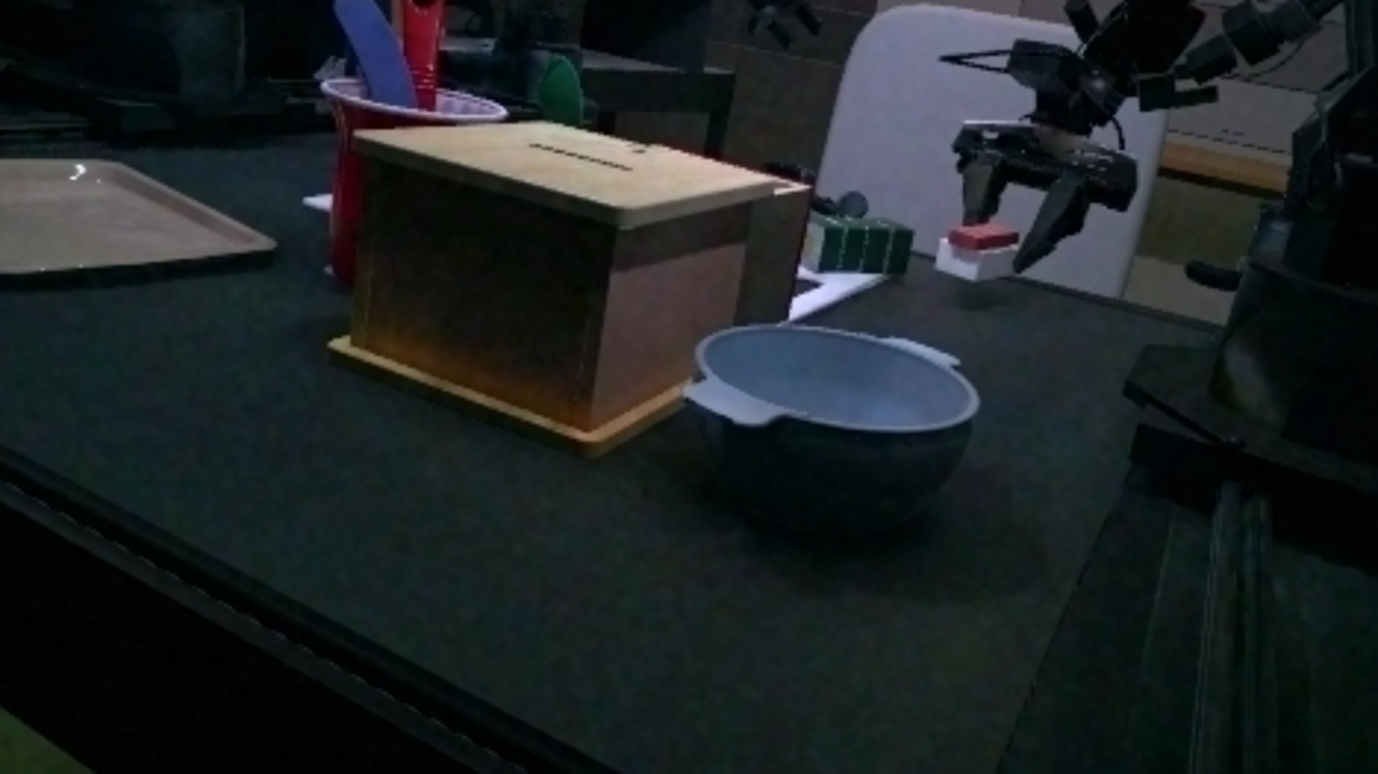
Query: Ignore everything else; how wide is the light blue bowl at (890, 410)? Roughly is fine.
Result: roughly 11 centimeters
Query: I'm wondering how far the tray at (86, 201) is from the light blue bowl at (890, 410). Roughly is fine.
Result: roughly 53 centimeters
Query: How far is the blue utensil at (381, 39) from me, looking through this camera? Roughly is fine.
Result: roughly 60 centimeters
Query: Camera-to-red utensil at (425, 27) range? Roughly is fine.
Result: roughly 63 centimeters
